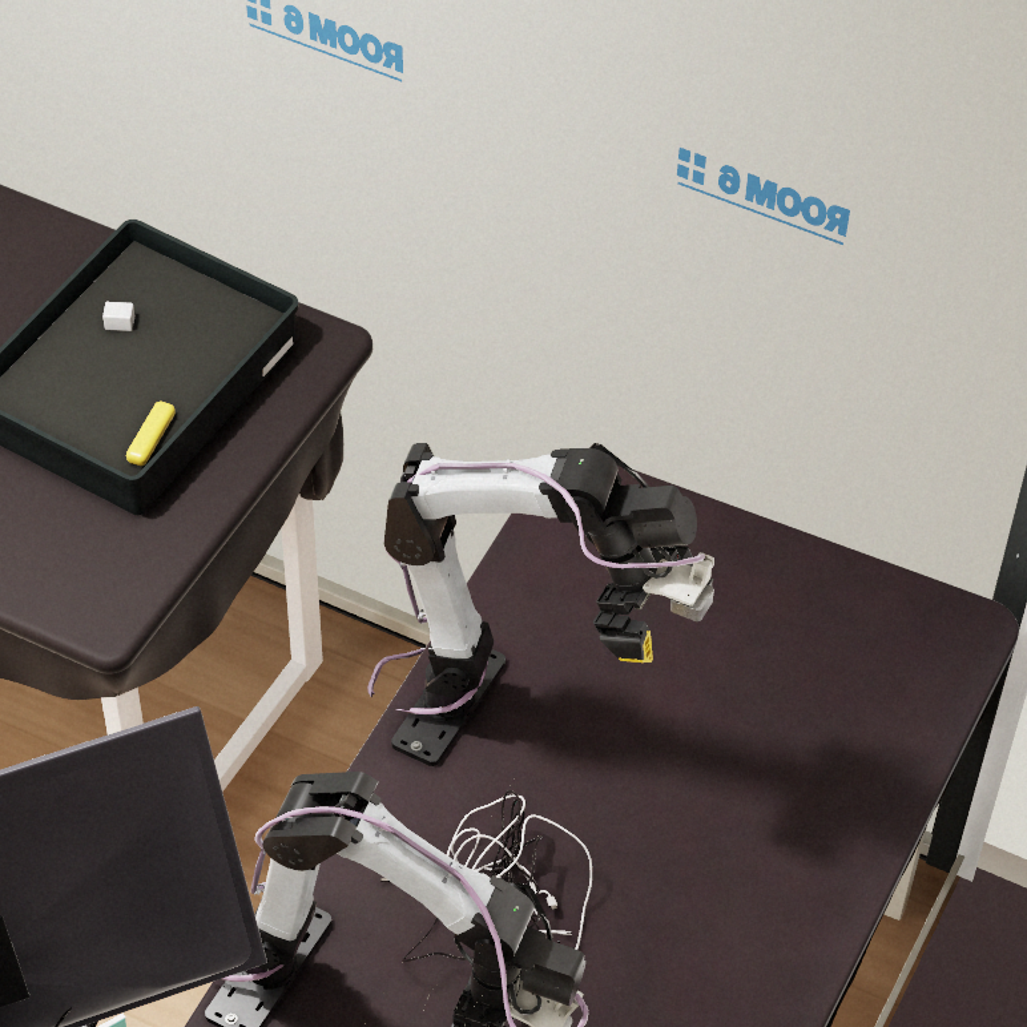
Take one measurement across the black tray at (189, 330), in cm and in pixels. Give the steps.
True span ~ 32.0 cm
Edges: (55, 291), (213, 434)
Span in pixels = sqrt((213 - 55)**2 + (434 - 291)**2) = 213 px
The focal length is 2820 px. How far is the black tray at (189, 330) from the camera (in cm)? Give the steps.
Distance = focal length * true span / span in pixels = 2820 * 32.0 / 213 = 423.7 cm
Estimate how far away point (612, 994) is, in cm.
350.0
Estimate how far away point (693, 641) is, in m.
3.820
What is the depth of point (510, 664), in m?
3.789
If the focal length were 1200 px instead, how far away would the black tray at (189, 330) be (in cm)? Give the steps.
Distance = focal length * true span / span in pixels = 1200 * 32.0 / 213 = 180.3 cm
